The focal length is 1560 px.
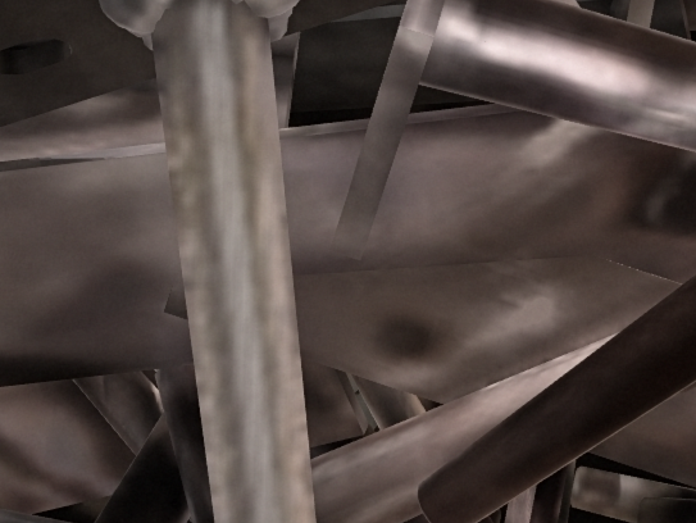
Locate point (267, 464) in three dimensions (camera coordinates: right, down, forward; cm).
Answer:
(-1.1, 2.8, 21.2)

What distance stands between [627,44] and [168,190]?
0.284ft

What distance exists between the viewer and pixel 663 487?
38.0 cm

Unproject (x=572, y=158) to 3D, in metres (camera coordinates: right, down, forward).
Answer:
(0.041, -0.019, 0.284)

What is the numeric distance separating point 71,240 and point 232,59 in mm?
71

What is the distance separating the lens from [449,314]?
0.965 ft

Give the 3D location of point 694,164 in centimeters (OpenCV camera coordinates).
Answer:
(6.3, -1.8, 28.6)

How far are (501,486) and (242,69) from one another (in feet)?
0.28

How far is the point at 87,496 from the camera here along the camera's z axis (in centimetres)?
36.8

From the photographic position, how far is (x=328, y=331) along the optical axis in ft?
0.96

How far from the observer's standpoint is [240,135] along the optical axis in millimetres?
228

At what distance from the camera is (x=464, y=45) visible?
9.91 inches

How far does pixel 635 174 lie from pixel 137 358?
0.328 ft

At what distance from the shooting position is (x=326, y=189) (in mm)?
285

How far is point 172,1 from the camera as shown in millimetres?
234

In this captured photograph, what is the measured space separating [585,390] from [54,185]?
0.333ft

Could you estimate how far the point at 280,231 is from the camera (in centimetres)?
22.7
